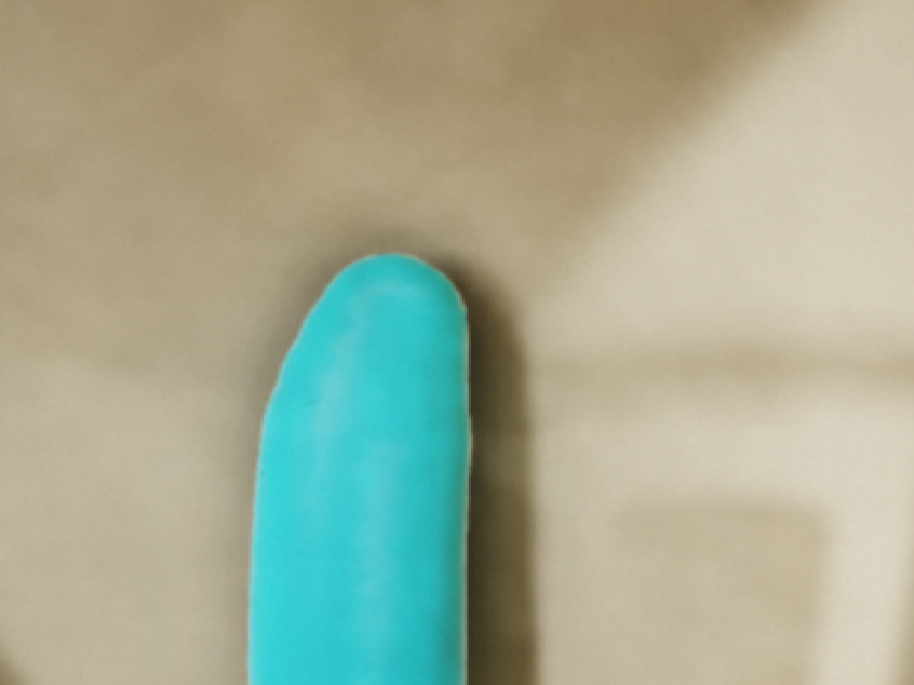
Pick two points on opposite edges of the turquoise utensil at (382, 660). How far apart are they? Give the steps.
Actual size ≈ 1.9 cm
Edge pixels: (248, 658), (466, 662)
Size in the image = √((466 − 248)² + (662 − 658)²) = 218 px
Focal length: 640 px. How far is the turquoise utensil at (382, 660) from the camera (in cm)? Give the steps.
Depth = focal length × actual size ÷ size in the image = 640 × 1.9 ÷ 218 = 5.6 cm
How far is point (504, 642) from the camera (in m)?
0.072
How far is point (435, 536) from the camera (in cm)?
5.5
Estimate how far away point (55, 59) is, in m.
0.057
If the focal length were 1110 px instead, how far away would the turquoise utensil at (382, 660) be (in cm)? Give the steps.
Depth = focal length × actual size ÷ size in the image = 1110 × 1.9 ÷ 218 = 9.7 cm
